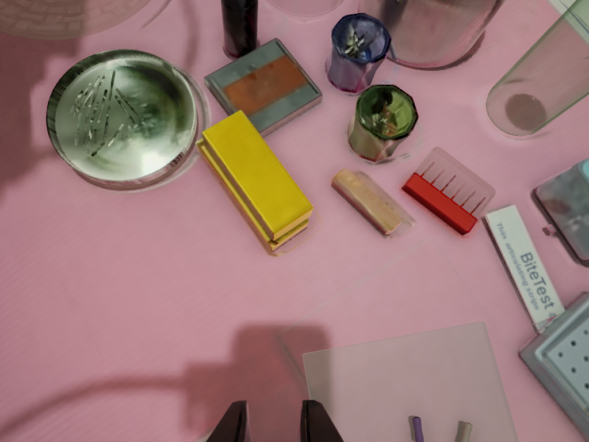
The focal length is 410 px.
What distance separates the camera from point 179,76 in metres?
0.22

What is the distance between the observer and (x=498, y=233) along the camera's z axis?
21.5 centimetres

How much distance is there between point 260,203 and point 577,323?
0.523ft

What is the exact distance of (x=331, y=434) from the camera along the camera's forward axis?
7.5 centimetres

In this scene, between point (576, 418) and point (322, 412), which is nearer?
point (322, 412)

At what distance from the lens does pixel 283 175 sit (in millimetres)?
190

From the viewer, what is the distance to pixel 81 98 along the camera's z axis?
21.6cm

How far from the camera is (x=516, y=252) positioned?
0.698ft

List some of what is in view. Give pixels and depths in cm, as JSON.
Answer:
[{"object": "yellow box", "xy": [273, 189], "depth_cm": 18.8}, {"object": "round metal dish", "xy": [153, 102], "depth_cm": 21.8}, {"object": "red bur stand", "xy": [448, 197], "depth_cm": 21.3}, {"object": "white articulating paper booklet", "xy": [530, 275], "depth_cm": 21.0}]

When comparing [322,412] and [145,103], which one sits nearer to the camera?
[322,412]

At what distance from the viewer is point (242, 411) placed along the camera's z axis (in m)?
0.08

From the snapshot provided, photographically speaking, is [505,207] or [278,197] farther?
[505,207]

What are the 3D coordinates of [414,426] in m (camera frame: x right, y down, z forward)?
(0.053, 0.091, 0.182)

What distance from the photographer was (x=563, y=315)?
0.20 metres

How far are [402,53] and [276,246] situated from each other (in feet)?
0.43

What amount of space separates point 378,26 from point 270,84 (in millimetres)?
64

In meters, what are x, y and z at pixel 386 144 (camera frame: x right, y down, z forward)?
(0.045, -0.037, 0.198)

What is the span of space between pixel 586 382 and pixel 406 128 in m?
0.14
